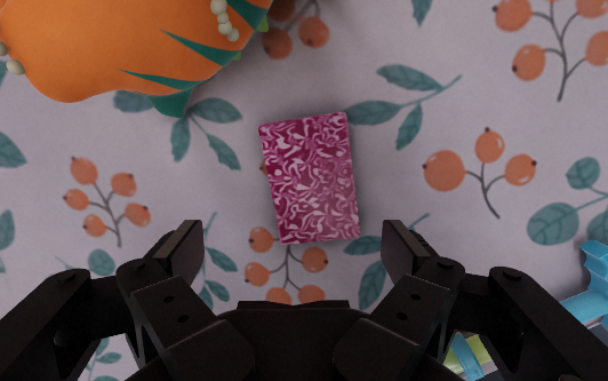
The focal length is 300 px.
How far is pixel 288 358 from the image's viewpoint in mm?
68

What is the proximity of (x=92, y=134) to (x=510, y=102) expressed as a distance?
0.283m

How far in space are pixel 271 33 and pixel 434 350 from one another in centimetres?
18.3

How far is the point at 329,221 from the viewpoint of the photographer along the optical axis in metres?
0.214

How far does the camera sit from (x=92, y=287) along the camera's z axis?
0.317 feet

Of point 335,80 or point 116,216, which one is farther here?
point 116,216

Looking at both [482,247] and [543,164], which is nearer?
[543,164]

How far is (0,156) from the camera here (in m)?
0.216

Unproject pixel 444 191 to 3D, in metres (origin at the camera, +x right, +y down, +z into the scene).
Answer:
(0.099, 0.000, 0.215)

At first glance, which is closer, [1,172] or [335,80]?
[335,80]

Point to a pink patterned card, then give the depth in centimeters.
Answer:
[294,167], 20.4 centimeters

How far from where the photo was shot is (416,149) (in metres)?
0.206

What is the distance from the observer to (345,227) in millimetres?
213

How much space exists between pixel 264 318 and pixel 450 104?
0.595 ft

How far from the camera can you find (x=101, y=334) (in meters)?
0.096

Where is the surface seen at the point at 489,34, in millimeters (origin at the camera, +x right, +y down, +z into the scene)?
(115, -97, 183)

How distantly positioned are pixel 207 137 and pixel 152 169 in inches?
1.87

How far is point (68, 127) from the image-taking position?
0.209 metres
